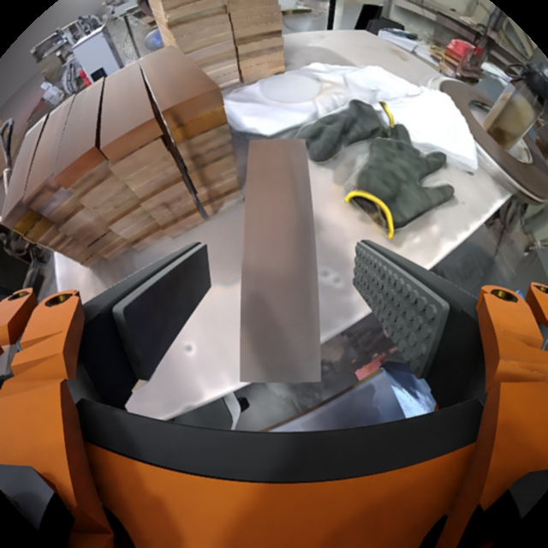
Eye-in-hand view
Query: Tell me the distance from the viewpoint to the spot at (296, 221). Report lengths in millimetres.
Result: 150mm
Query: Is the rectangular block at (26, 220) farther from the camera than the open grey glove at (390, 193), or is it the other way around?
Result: The open grey glove
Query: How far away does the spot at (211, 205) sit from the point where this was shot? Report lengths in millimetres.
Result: 244mm
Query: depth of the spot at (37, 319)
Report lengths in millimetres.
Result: 25mm
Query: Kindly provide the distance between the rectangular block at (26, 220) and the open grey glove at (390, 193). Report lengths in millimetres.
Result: 403mm
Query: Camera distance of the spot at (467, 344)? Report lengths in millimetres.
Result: 33mm
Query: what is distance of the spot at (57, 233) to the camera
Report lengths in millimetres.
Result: 184mm
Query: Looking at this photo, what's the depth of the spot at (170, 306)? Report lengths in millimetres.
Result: 65mm
